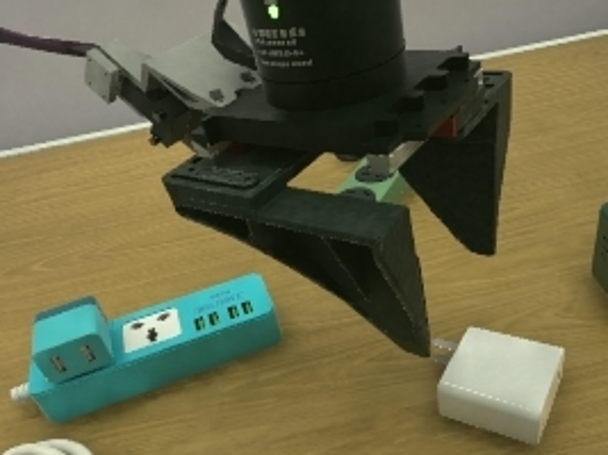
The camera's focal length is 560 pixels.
- I want to know how far the blue power strip at pixel x=165, y=342 is from the camera. Report lengths in mm.
= 353
- I want to know how far the small blue charger plug at pixel x=58, y=331 is from the camera. Report lengths in mm.
= 337
- I want to know how far the surface at x=135, y=153 is from the camera. Report lengths in mm.
= 730
- I want to know how far the surface at x=201, y=233 is from the camera. Report lengths in mm.
= 527
- I want to know how far the white square charger plug at pixel x=488, y=385 is from the camera. Report lengths in mm.
= 273
- I want to know how far the surface at x=488, y=399 is from the camera. Report lengths in mm.
= 268
- Depth of the surface at x=53, y=292 from the viewer in mm?
= 489
- camera to the surface at x=447, y=437 distance pls
Report lengths in mm.
= 283
